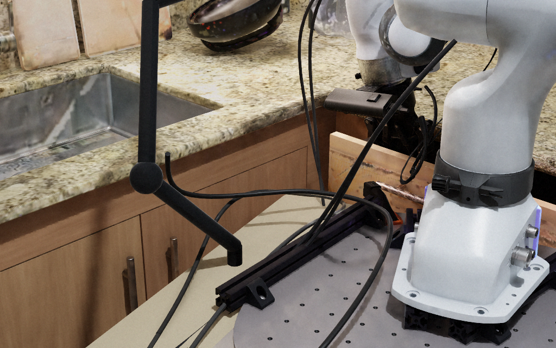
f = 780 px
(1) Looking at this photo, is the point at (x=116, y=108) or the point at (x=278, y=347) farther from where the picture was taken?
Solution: the point at (x=116, y=108)
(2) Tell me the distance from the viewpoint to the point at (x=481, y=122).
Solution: about 89.0 centimeters
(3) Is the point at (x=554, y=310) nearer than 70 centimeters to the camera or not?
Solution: no
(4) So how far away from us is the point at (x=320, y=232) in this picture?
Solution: about 109.2 centimeters
